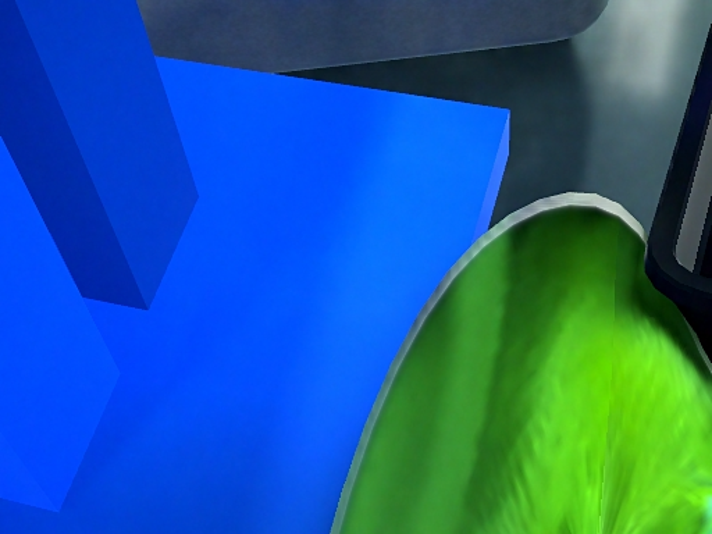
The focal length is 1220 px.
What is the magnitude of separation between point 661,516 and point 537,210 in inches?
3.85

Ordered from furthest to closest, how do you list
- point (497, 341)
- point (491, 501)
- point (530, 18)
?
1. point (530, 18)
2. point (497, 341)
3. point (491, 501)

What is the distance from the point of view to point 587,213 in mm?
328

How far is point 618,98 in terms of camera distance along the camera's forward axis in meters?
1.102

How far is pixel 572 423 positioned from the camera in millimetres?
280

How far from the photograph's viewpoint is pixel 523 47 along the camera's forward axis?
1.148 meters

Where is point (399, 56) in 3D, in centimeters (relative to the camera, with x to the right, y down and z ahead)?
(3.8, -18.2, 105.8)

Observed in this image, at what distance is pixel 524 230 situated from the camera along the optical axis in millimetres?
324

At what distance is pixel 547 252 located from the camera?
317mm

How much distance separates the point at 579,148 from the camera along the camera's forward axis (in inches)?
42.28

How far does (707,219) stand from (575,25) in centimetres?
71.3

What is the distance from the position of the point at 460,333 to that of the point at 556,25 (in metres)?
0.782

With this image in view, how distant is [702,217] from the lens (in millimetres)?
356

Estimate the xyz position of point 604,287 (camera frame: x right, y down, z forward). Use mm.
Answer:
(63, 5, 310)

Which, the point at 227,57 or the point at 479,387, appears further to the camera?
the point at 227,57

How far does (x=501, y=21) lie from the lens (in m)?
1.030

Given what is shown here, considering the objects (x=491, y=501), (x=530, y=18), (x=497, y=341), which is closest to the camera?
(x=491, y=501)

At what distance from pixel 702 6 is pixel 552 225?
0.908m

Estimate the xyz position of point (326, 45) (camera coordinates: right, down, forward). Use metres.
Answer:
(-0.025, -0.188, 1.039)

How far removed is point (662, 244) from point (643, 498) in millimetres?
69

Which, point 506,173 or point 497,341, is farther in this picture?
point 506,173

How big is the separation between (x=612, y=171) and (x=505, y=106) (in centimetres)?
11.9
